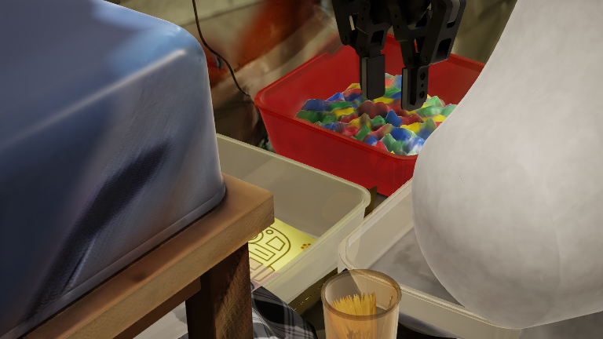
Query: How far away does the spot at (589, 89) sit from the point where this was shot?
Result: Somewhere near 48.5 cm.
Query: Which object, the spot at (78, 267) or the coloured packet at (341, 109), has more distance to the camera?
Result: the coloured packet at (341, 109)
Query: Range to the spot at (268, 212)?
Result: Roughly 70.4 cm from the viewpoint.
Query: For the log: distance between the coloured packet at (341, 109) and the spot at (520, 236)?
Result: I'd say 77.1 cm.
